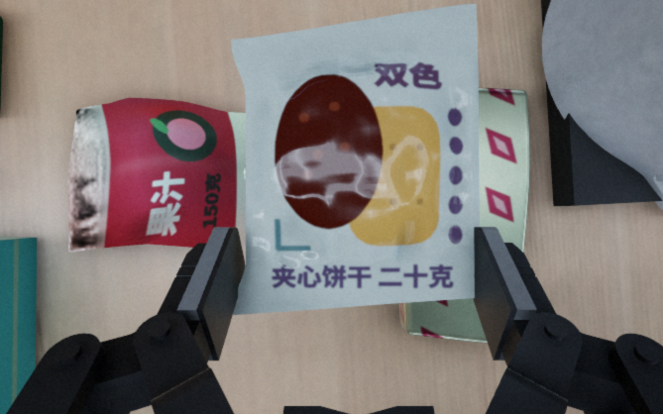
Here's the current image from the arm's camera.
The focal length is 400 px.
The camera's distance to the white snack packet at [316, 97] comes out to 5.0 inches.
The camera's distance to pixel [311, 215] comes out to 5.0 inches.
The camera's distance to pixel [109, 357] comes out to 3.8 inches.
